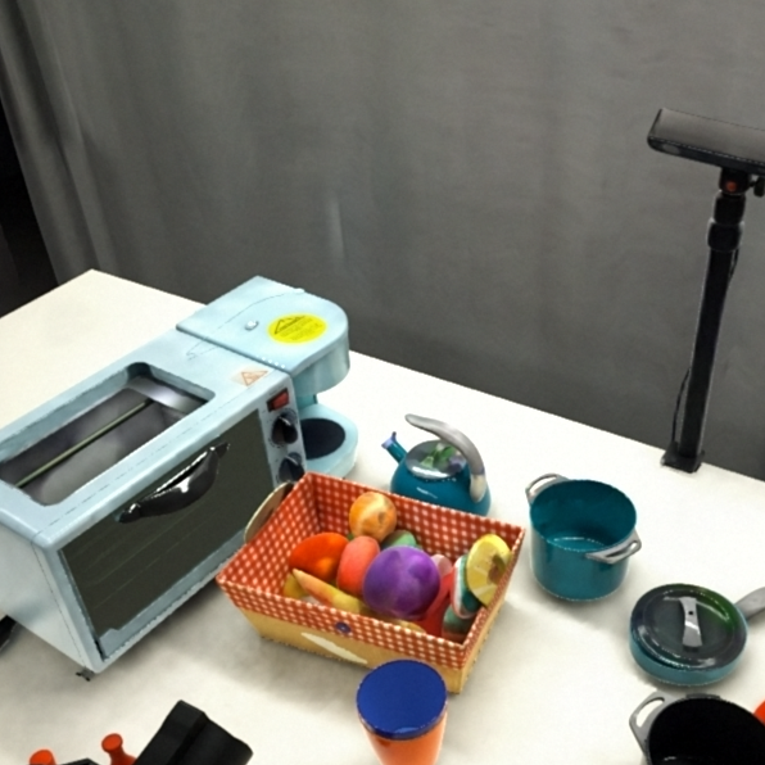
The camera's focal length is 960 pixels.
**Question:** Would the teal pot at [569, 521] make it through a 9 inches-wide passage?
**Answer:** Yes

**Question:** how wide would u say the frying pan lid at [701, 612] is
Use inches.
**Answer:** ~4.4 inches

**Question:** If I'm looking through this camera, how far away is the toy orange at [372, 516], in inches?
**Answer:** ~38.4 inches

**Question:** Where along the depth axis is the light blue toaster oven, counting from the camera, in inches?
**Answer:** ~38.8 inches

